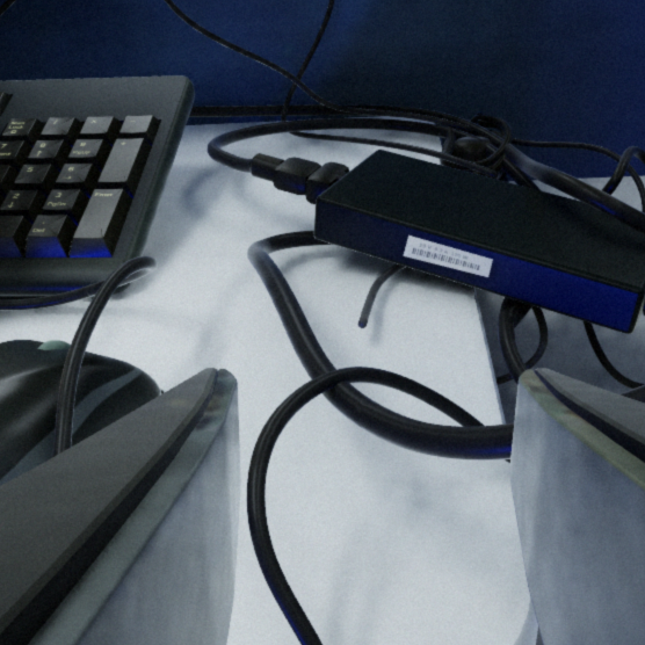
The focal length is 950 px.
Query: Range to the power supply @ (404, 207)? Answer in centimetres. No need to be exact.
Result: about 37 centimeters
Query: What distance is there between point (574, 275) and the power supply @ (404, 207)? Answer in centimetres. No need to be exact.
Result: about 7 centimeters
Query: In terms of depth, which comes first from the camera: point (507, 87) or the thick cable @ (487, 447)?
Result: the thick cable @ (487, 447)
